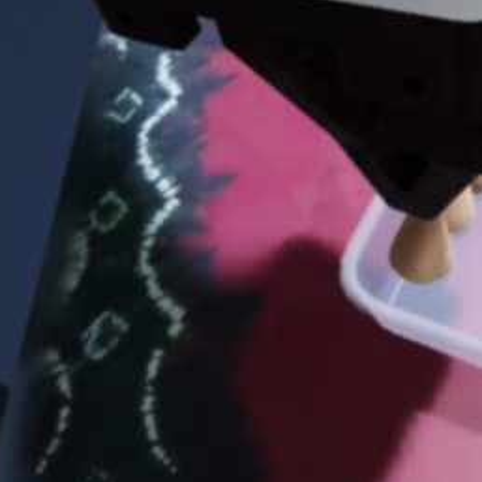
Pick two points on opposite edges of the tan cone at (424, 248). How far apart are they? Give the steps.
True span: about 1.7 cm
Edge pixels: (390, 250), (446, 247)
Span in the image = sqrt((446 - 390)^2 + (250 - 247)^2) = 56 px
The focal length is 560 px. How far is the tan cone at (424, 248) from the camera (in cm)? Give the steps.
Distance from the camera = focal length * true span / span in the image = 560 * 1.7 / 56 = 17.0 cm
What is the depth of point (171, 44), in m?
0.081
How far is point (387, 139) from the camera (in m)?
0.080
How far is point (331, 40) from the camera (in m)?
0.063
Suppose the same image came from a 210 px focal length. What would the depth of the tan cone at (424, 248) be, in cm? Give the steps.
Distance from the camera = focal length * true span / span in the image = 210 * 1.7 / 56 = 6.4 cm
